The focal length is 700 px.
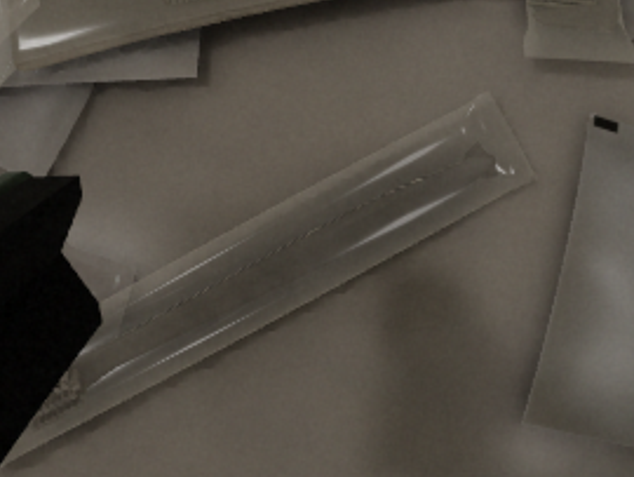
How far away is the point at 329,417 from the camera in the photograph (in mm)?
193

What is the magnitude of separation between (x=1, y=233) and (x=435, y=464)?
0.152m

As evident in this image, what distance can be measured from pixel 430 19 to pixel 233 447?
0.139 metres

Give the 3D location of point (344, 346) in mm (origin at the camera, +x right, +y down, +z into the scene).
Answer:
(7, 30, 195)

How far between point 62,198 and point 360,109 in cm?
13.1

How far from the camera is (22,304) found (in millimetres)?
79

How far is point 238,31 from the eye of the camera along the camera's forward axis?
0.207m

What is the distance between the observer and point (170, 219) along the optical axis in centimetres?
20.3

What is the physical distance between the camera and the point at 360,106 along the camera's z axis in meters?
0.202

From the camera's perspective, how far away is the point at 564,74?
19.8 cm

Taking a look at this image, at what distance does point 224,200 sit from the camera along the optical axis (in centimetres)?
20.2

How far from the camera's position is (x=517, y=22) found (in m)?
0.201

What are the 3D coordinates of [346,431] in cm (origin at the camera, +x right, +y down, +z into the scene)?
(0.8, 5.4, 19.2)

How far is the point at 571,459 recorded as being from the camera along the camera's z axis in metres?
0.186

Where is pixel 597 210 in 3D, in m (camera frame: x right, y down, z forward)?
(0.080, -0.008, 0.189)
